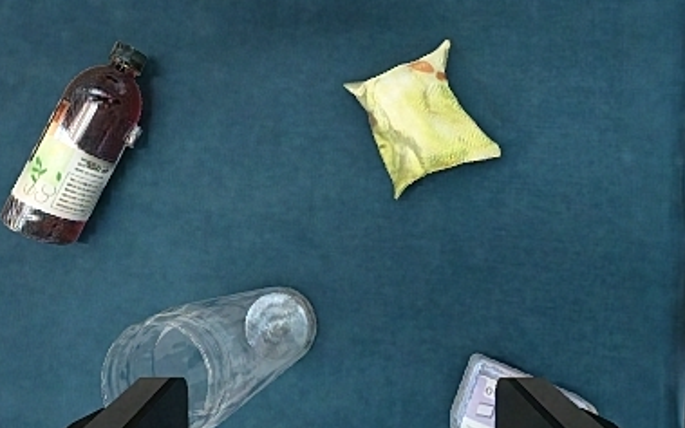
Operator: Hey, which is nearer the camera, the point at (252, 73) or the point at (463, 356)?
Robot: The point at (463, 356).
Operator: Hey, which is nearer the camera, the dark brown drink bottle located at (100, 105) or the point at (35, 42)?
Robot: The dark brown drink bottle located at (100, 105).
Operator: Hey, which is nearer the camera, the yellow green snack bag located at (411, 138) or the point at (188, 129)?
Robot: The yellow green snack bag located at (411, 138).
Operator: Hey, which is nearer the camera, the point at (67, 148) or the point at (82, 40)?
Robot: The point at (67, 148).
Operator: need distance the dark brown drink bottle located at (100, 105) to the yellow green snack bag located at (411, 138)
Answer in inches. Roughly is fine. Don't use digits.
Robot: Eleven inches.
